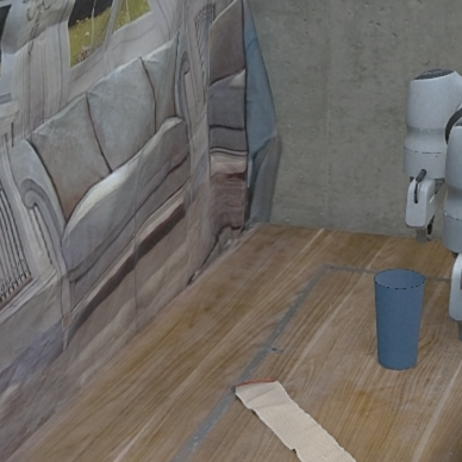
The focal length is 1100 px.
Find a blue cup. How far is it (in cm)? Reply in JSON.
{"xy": [389, 287], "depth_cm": 200.8}
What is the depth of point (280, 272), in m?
2.433
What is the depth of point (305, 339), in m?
2.125
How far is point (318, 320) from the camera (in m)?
2.199
